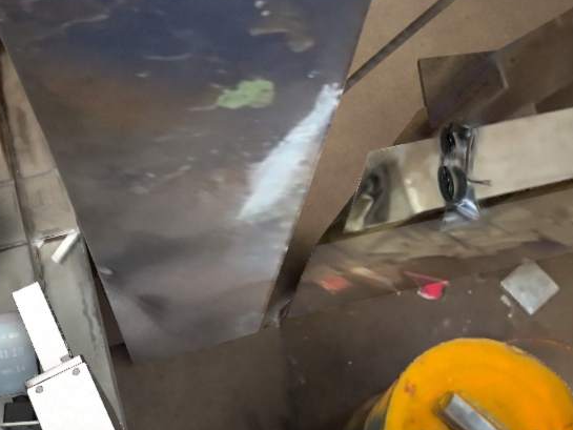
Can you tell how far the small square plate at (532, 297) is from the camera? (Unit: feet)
Roughly 5.1 ft
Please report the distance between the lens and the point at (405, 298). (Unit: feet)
Roughly 5.1 ft
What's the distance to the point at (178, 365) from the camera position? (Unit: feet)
Roughly 4.8 ft
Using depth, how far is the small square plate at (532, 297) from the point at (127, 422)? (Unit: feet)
Roughly 2.5 ft
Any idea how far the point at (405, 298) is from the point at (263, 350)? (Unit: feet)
Roughly 0.9 ft
